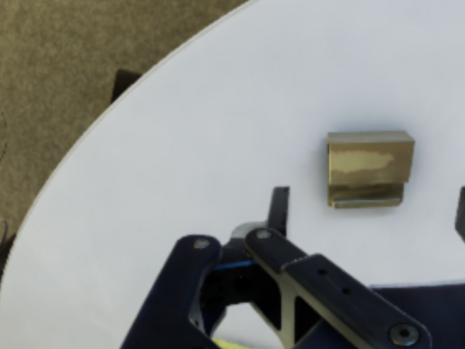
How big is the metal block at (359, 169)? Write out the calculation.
Physical size ~ 4.3 cm
Edges: (328, 169), (410, 169)
Size in pixels = 410 - 328 = 82 px
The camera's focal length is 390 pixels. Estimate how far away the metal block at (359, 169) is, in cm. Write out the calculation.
Depth = focal length * physical size / size in pixels = 390 * 4.3 / 82 = 20.5 cm
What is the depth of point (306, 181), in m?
0.21
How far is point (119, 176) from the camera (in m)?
0.22
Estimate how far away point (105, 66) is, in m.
0.92
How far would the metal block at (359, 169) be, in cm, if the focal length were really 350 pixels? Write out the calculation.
Depth = focal length * physical size / size in pixels = 350 * 4.3 / 82 = 18.4 cm
